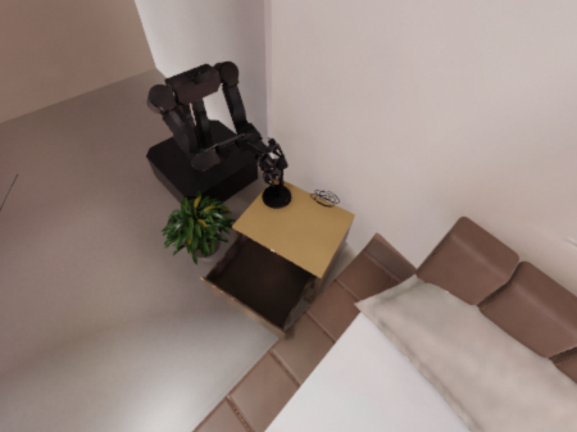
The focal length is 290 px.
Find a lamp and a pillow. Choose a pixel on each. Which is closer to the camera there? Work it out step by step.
Lamp: at (275, 200), depth ≈ 156.0 cm
Pillow: at (521, 409), depth ≈ 83.8 cm
Depths: 83.8 < 156.0
Closer: pillow
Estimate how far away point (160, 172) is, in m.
1.922
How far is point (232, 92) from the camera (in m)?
1.671
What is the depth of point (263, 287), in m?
1.405
